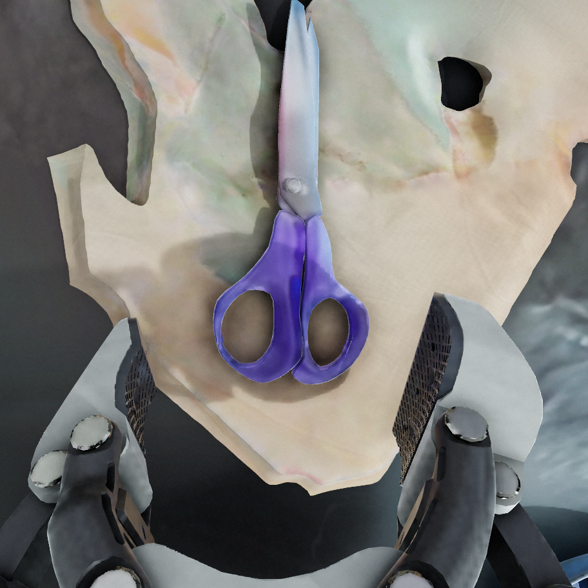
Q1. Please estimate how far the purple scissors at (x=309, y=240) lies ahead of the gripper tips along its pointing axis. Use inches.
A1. 0.7 in

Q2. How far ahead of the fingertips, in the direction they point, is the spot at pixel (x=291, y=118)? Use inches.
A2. 1.3 in

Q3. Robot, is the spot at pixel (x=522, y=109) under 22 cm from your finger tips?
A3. Yep

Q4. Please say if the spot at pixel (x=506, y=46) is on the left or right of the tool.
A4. Right

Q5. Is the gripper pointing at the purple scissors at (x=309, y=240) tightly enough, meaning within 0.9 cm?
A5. Nope

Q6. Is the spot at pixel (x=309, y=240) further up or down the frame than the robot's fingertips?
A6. Up

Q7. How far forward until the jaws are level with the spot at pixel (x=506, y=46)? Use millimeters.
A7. 48 mm

